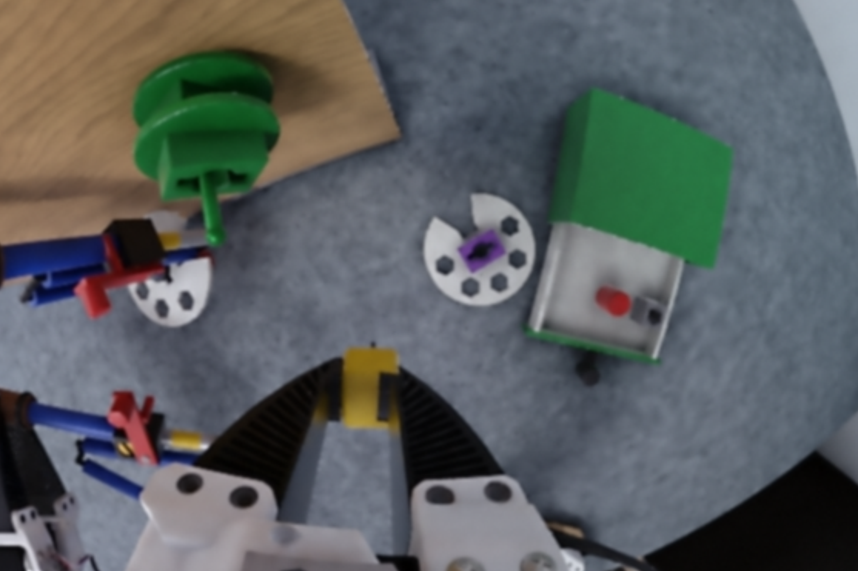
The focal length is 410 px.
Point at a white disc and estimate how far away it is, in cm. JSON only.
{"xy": [439, 231], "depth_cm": 22.7}
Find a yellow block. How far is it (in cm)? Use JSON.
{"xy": [364, 371], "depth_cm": 10.9}
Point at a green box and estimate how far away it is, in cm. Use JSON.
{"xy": [653, 210], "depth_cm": 16.9}
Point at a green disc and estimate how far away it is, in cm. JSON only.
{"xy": [231, 151], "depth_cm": 8.0}
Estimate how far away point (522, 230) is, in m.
0.221
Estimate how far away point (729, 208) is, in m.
0.201
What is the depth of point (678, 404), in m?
0.233
